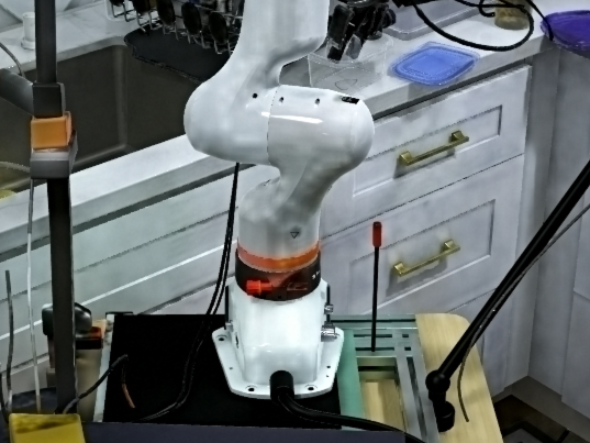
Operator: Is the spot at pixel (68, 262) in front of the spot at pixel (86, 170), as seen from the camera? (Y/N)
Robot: Y
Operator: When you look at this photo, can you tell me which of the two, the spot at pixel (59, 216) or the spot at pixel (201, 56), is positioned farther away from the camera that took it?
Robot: the spot at pixel (201, 56)
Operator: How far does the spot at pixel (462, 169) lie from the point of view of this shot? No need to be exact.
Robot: 2.9 m
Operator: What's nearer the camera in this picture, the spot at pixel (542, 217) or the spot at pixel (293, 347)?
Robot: the spot at pixel (293, 347)
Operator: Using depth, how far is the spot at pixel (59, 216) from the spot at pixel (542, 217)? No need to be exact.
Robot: 1.5 m
